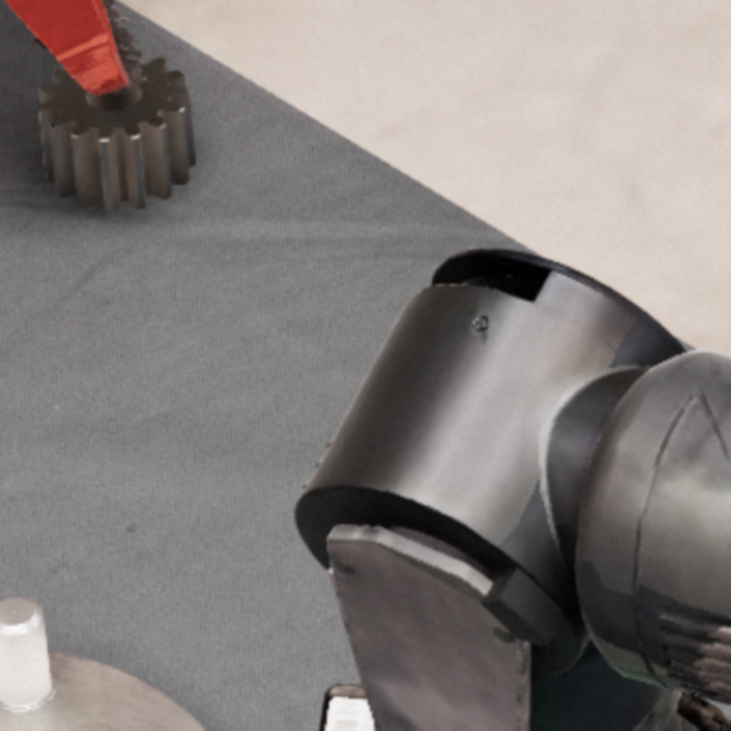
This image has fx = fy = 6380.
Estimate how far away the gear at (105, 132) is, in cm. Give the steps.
True size ≈ 4.3 cm
Endpoints: (41, 139), (193, 124)
Apparent size = √((193 - 41)² + (139 - 124)²) = 153 px
Depth = focal length · true size / apparent size = 6380 · 4.3 / 153 = 179.3 cm
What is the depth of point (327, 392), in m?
1.700
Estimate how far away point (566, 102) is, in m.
3.273
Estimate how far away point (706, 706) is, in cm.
131.6
